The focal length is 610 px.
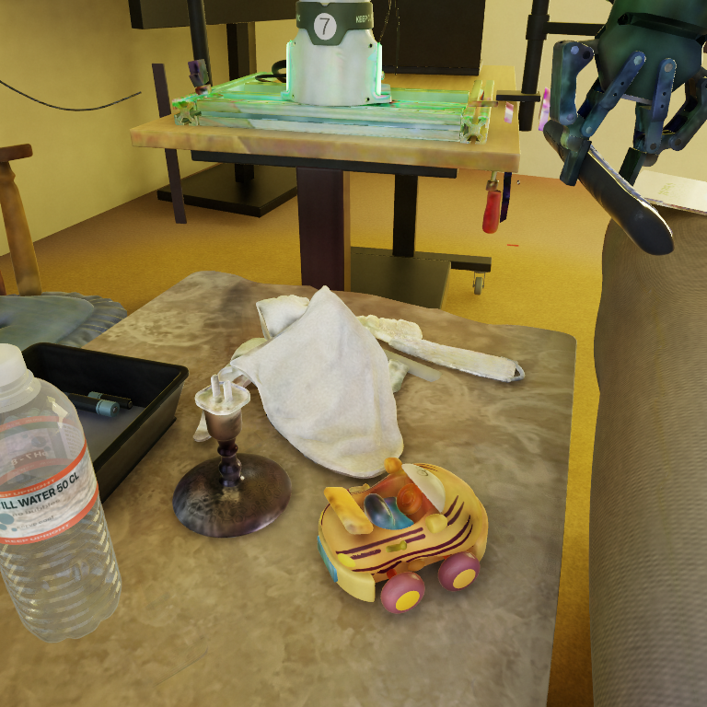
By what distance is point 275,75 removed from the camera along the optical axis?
1.066m

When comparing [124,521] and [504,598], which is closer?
[504,598]

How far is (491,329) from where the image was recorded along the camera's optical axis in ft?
2.443

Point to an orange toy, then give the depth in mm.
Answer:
[407, 516], 430 mm

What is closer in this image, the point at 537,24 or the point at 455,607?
the point at 455,607

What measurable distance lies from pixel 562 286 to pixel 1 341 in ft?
6.074

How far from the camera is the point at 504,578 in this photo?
43.1 cm

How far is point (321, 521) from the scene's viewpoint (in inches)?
16.58

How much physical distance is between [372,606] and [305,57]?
82.9 centimetres

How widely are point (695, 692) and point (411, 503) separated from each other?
0.200 meters

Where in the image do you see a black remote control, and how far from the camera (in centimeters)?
(637,224), 41.8 centimeters

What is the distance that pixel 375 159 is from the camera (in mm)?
915

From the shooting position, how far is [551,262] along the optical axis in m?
2.418

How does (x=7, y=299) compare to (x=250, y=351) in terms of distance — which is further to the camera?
(x=7, y=299)

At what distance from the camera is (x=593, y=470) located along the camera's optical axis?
0.441 metres

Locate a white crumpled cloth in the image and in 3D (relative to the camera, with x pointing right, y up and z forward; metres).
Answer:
(307, 347), at (-0.044, 0.006, 0.576)

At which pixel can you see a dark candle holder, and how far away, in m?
(253, 483), 0.487 m

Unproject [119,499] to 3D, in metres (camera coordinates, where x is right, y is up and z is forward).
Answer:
(-0.188, -0.117, 0.491)

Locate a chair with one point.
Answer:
[12,214]

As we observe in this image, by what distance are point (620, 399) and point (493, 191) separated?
0.667 m

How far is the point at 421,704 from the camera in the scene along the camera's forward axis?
1.164ft

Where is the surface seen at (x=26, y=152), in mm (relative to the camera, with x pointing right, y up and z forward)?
(-536, 329, 1001)
